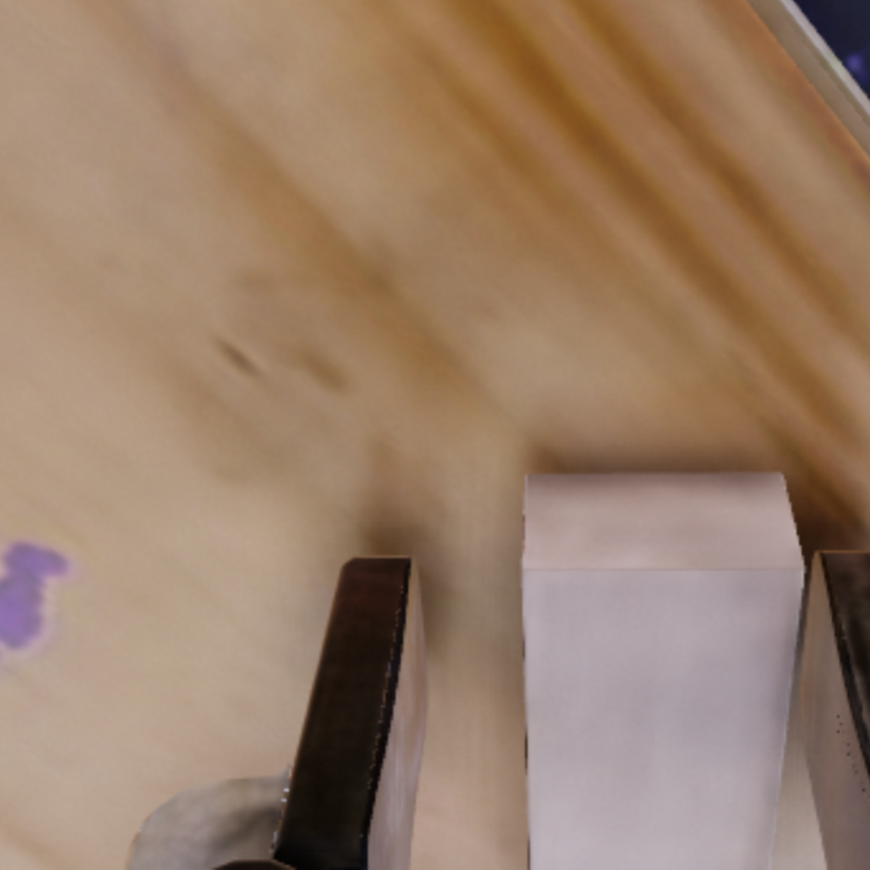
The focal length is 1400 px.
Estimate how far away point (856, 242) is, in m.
0.121
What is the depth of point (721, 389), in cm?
12.9
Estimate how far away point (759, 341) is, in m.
0.126
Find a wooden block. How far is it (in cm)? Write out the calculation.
Location: (668, 698)
Edges: (525, 670), (793, 670)
Size in the image = 793 − 525 = 268 px
Actual size ≈ 2.4 cm
Depth = focal length × actual size / size in the image = 1400 × 2.4 / 268 = 12.5 cm
